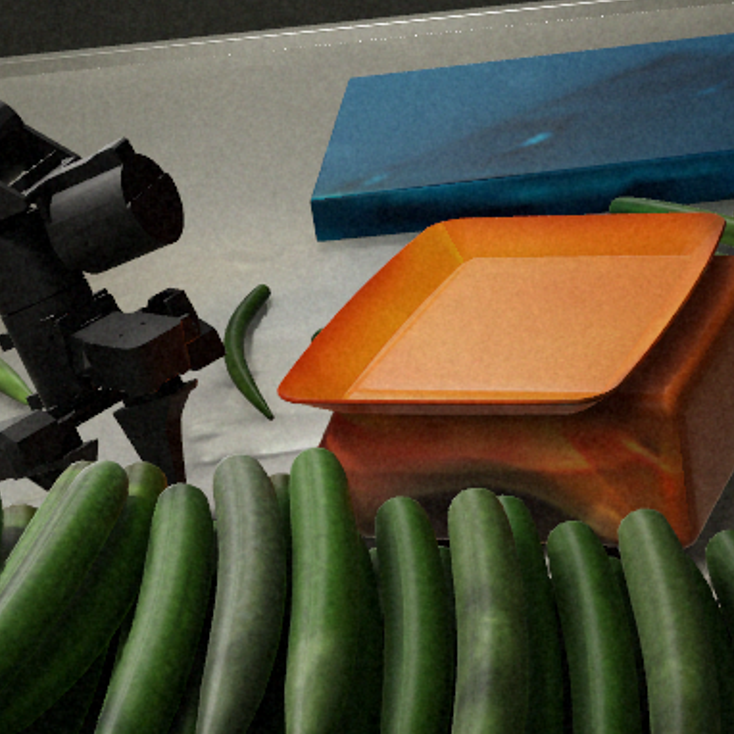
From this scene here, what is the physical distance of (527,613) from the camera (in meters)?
1.05

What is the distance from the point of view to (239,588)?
98.3cm

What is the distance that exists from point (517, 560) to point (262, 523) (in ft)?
0.39

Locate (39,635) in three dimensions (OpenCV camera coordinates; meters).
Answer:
(-0.134, 0.109, 0.956)

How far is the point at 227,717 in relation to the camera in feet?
2.99

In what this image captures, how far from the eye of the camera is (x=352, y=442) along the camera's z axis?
4.601 feet

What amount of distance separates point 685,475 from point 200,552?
0.38 metres

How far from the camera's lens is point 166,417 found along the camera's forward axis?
1452 millimetres

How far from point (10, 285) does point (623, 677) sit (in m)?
0.55

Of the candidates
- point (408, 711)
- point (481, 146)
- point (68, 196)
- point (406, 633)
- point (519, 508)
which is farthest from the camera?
point (481, 146)

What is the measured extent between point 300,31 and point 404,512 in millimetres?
1509

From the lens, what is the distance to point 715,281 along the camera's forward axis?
57.54 inches

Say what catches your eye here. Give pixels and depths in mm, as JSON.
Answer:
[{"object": "blue board", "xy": [729, 120], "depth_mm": 1973}]

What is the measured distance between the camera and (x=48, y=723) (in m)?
0.98

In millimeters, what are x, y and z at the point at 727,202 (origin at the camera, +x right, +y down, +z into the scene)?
(295, -135, 1914)

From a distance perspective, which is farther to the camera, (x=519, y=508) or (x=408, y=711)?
(x=519, y=508)

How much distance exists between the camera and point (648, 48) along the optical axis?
7.240ft

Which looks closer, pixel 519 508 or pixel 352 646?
pixel 352 646
